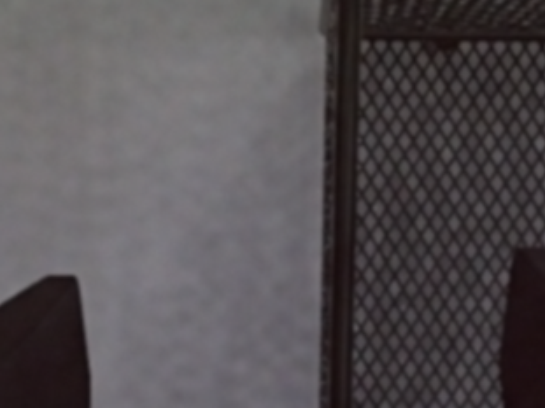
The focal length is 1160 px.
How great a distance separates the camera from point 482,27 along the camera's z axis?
25.0cm

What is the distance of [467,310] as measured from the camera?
261 millimetres

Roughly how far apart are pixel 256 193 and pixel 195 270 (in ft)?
0.077

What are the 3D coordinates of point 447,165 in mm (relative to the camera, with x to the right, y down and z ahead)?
(40, -9, 261)

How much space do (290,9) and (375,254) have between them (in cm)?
6.1

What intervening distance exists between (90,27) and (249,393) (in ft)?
0.309

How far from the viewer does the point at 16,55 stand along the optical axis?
0.274m

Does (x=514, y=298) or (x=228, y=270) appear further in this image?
(x=228, y=270)

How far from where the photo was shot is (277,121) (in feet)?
0.895

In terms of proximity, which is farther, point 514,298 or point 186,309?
point 186,309

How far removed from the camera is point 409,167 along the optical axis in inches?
10.73

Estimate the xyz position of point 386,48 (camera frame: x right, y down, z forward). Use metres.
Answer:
(0.026, -0.035, 0.261)

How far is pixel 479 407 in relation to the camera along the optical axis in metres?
0.262

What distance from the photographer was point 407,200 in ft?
0.858

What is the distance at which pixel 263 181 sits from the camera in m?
0.273

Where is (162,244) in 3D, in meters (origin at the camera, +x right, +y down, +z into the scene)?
(-0.026, 0.010, 0.274)

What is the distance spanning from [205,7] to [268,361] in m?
0.085

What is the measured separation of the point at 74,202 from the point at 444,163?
8.7 cm

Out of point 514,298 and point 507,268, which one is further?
point 507,268

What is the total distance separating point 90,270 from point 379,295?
6.9 cm

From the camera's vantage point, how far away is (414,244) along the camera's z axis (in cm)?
26.2
